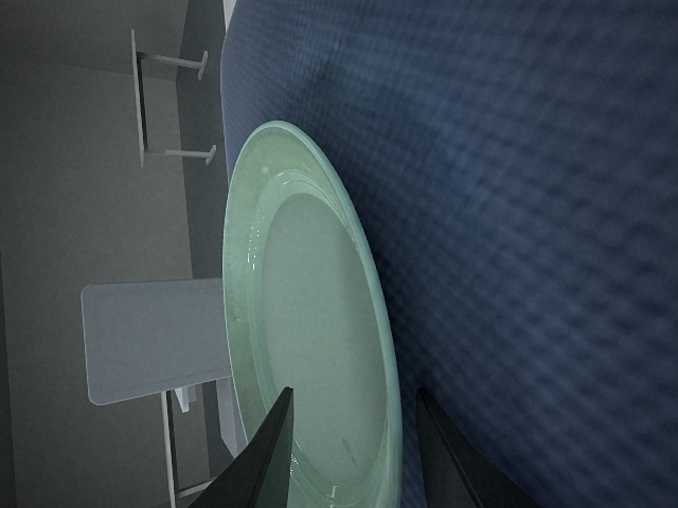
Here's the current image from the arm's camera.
Tell me the distance from the viewpoint to point (671,503). (Unit: inches)
Answer:
2.4 inches
Give me the range from the camera to point (252,11). (Unit: inches)
Answer:
9.2 inches
How far from the camera would you say point (543,167) is? (Unit: inches)
Answer:
3.0 inches
How far from the camera would you say point (122,358) is? (Unit: inches)
Answer:
47.9 inches
Which is nearer to the camera, would you say: point (464,147) or point (325,36)?
Answer:
point (464,147)
I'd like to know the distance between point (122,358) and point (252,11). (Unit: inches)
Answer:
51.0 inches
